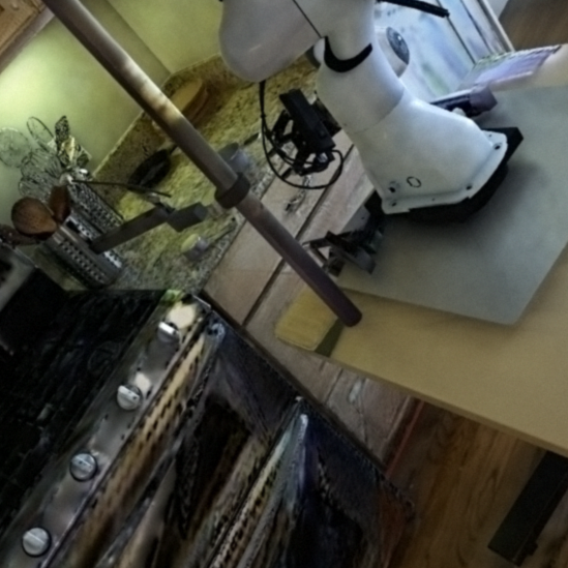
From the viewpoint of this photo, pixel (82, 127) is 2.0 m away.
Seen from the camera, of pixel (165, 198) and the black stove at (154, 298) the further one is pixel (165, 198).
The z-distance from the camera to the brown wooden spoon at (33, 210) is 1.6 m.
When pixel (477, 198) and the small silver measuring cup at (188, 247) are compared by camera distance, the farther is the small silver measuring cup at (188, 247).
Comparing pixel (389, 429) with pixel (19, 23), the nearer to the camera is pixel (19, 23).
The 3D distance between the brown wooden spoon at (33, 210) and the small silver measuring cup at (188, 247) comes to 0.4 m.
In camera coordinates, pixel (370, 485) has a depth of 1.7 m.
Pixel (306, 82) has a depth from the camera of 1.7 m.
